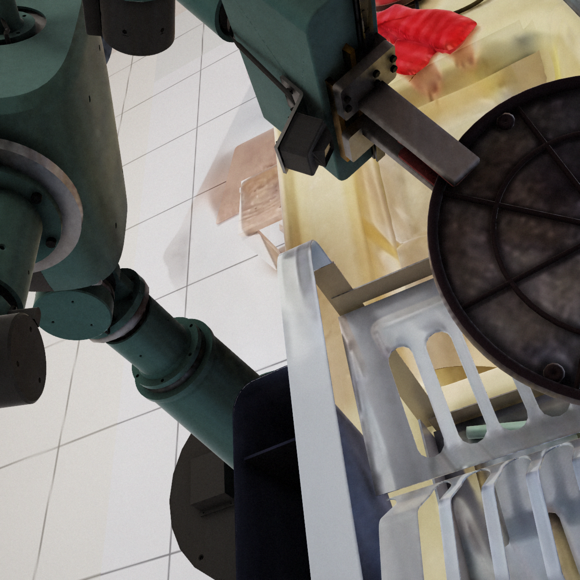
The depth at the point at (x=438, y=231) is 0.353m.
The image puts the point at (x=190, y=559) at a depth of 1.445m.
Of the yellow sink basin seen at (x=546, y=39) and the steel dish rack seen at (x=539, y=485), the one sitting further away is the yellow sink basin.
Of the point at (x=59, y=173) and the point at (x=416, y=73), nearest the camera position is the point at (x=59, y=173).
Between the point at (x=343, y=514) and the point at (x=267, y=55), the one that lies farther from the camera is the point at (x=267, y=55).
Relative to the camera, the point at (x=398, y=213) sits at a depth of 0.979m.
